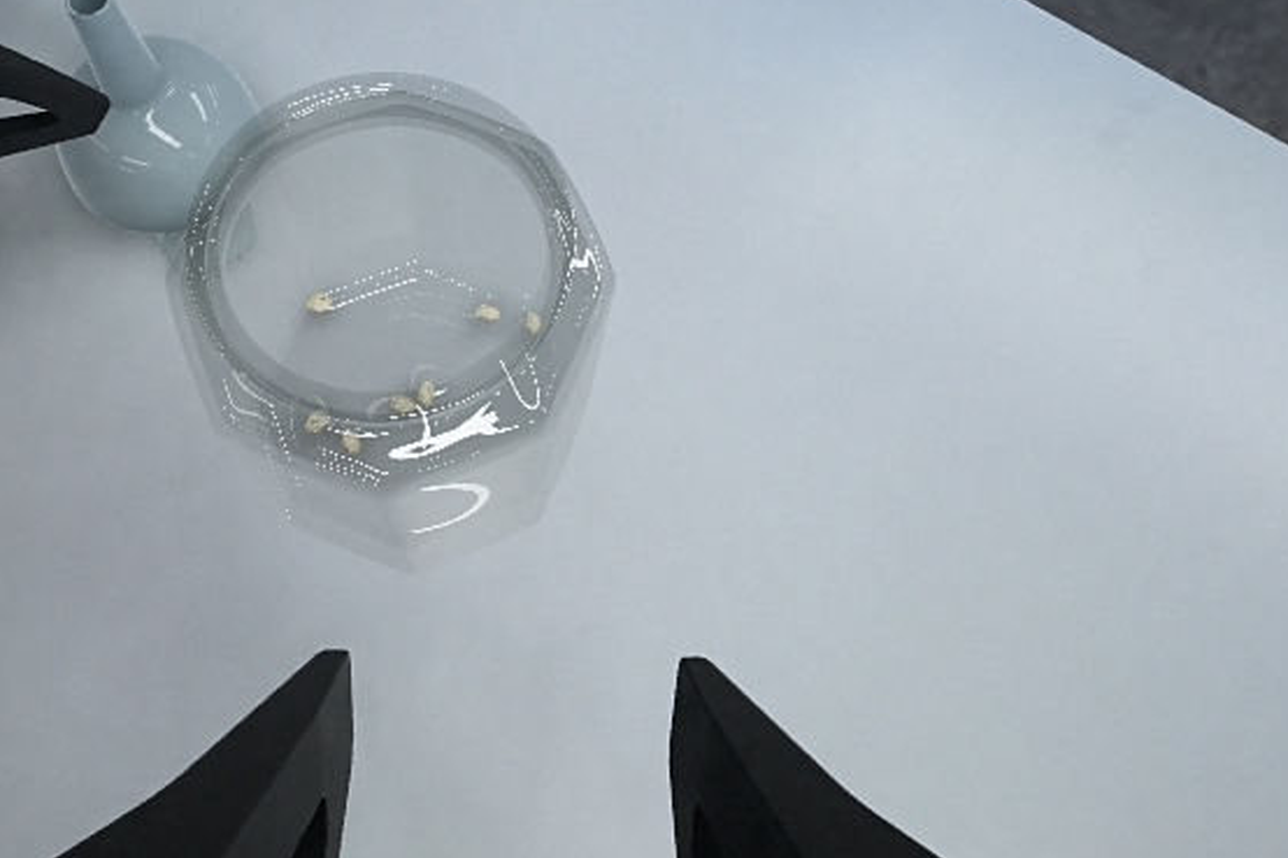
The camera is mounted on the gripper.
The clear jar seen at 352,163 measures 10.9 cm across.
